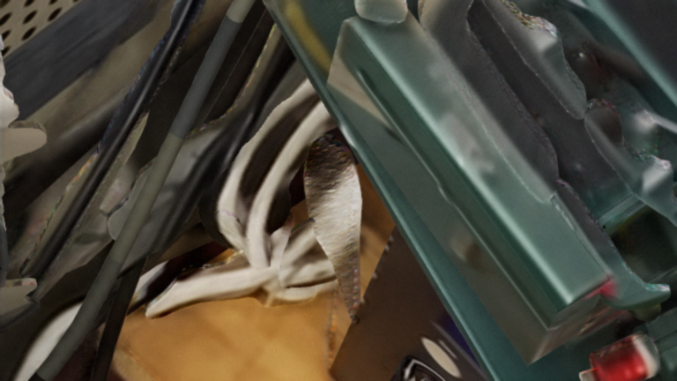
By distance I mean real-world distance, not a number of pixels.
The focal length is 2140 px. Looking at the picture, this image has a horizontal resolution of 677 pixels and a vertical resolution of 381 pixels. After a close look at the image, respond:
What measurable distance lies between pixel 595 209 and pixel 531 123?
1.15 inches

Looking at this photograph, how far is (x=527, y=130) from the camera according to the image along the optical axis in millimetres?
580

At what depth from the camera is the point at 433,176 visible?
58.5 centimetres

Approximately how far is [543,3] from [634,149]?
52 mm

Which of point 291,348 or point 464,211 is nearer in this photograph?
point 464,211

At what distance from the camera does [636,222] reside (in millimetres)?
617

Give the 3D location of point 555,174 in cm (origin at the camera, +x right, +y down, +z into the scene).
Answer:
(5.8, -0.4, 57.5)

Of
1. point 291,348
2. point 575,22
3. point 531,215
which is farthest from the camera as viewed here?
point 291,348

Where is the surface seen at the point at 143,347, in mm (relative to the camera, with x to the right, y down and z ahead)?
(-72, 58, 788)

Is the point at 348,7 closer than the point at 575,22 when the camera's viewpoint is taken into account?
No

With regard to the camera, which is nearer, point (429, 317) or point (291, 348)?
point (429, 317)

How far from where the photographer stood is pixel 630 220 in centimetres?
60.9

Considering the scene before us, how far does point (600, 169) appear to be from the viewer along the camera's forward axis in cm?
59.0

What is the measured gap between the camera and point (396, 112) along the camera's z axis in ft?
1.920

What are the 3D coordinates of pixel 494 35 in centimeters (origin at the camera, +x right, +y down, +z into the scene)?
(4.4, -4.4, 60.3)

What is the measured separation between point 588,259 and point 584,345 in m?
0.067

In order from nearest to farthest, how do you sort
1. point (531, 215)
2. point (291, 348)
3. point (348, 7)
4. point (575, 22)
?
1. point (531, 215)
2. point (575, 22)
3. point (348, 7)
4. point (291, 348)

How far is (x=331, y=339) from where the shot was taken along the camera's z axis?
800mm

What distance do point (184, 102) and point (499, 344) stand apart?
135 mm

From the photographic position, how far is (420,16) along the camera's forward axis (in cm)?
59.1

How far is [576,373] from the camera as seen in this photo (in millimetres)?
622

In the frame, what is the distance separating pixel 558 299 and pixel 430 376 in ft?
0.521

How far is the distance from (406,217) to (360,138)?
0.029 m
